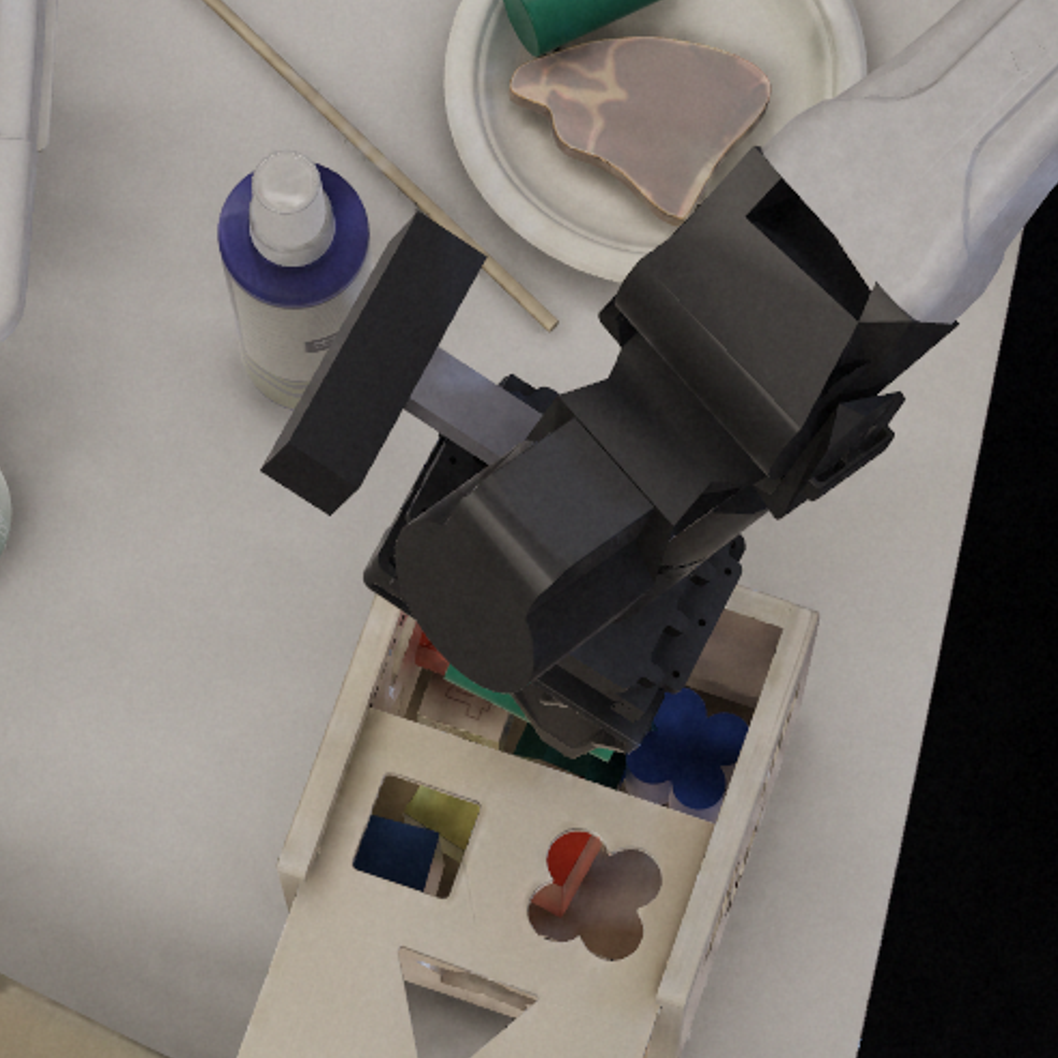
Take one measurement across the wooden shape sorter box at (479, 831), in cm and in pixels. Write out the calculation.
Physical size ≈ 14.4 cm
Opposite edges: (309, 773), (728, 917)
Size in pixels = √((728 − 309)² + (917 − 773)²) = 443 px
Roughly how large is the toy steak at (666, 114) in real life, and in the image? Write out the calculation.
Physical size ≈ 7.0 cm
Opposite edges: (568, 47), (728, 156)
Size in pixels = √((728 − 568)² + (156 − 47)²) = 194 px
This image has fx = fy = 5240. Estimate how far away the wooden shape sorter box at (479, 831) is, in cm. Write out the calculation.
Distance = focal length × physical size / size in pixels = 5240 × 14.4 / 443 = 170.3 cm
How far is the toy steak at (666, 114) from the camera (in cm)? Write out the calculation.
Distance = focal length × physical size / size in pixels = 5240 × 7.0 / 194 = 189.1 cm
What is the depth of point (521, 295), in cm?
187.4
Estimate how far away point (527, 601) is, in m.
1.455
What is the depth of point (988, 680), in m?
2.625
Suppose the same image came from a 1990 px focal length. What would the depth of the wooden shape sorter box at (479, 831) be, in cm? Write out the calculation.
Distance = focal length × physical size / size in pixels = 1990 × 14.4 / 443 = 64.7 cm
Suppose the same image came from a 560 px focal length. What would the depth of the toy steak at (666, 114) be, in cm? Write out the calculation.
Distance = focal length × physical size / size in pixels = 560 × 7.0 / 194 = 20.2 cm
